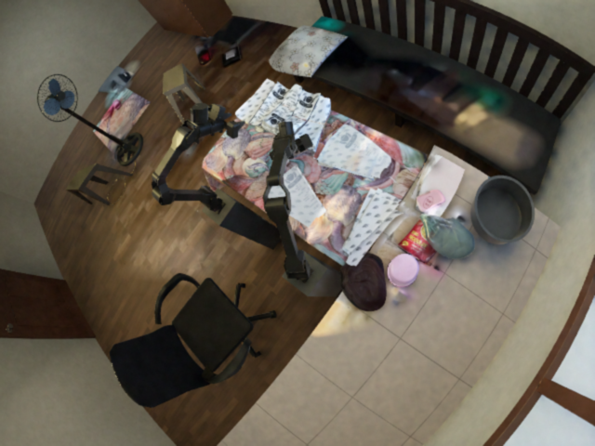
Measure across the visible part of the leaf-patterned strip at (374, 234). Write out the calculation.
Physical span ≈ 28.9 cm
Opposite edges: (348, 264), (397, 210)
Apparent span = sqrt((397 - 348)^2 + (264 - 210)^2) = 73 px
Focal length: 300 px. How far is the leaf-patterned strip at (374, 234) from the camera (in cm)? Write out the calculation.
Depth = focal length * physical span / apparent span = 300 * 28.9 / 73 = 118.8 cm
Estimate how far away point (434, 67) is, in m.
1.673
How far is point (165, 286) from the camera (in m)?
1.552
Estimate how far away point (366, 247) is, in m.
1.127
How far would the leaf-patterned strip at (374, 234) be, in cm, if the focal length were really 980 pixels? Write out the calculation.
Depth = focal length * physical span / apparent span = 980 * 28.9 / 73 = 388.0 cm
